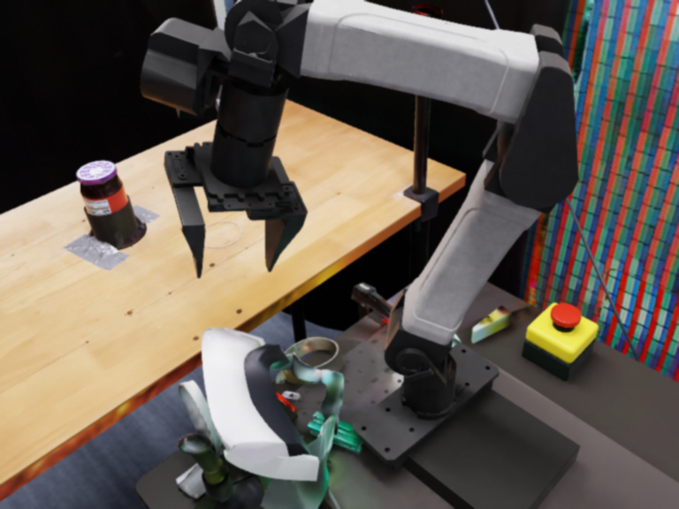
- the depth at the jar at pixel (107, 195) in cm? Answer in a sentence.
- That's 108.8 cm.
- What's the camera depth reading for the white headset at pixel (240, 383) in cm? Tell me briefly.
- 62.4 cm.
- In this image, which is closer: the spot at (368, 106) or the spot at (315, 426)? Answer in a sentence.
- The spot at (315, 426) is closest.
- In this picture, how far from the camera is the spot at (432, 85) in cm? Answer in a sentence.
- I'd estimate 51.0 cm.
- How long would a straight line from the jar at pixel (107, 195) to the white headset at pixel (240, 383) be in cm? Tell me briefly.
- Somewhere around 59.7 cm.
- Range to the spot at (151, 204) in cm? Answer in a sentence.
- The depth is 124.7 cm.
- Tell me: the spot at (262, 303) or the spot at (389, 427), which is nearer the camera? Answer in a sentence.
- Pretty sure it's the spot at (389, 427).
